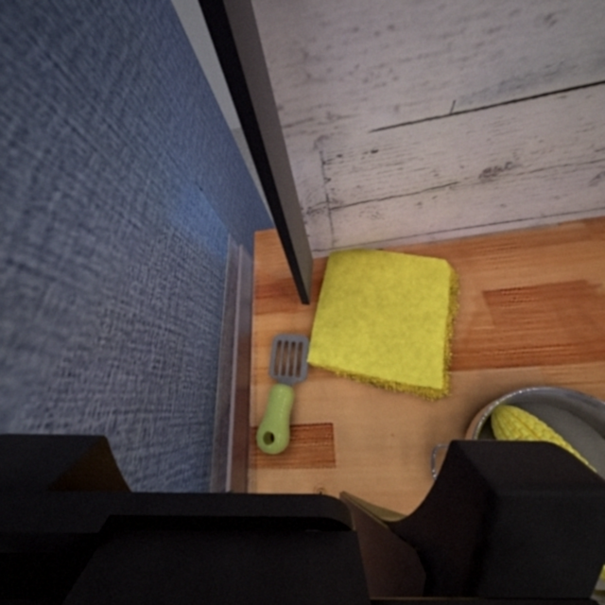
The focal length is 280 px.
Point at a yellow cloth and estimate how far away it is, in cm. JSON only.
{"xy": [356, 309], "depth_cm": 23.0}
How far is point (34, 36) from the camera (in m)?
0.12
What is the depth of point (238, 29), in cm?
7.4
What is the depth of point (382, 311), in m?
0.23
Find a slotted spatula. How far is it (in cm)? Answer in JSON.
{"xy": [273, 412], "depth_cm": 20.4}
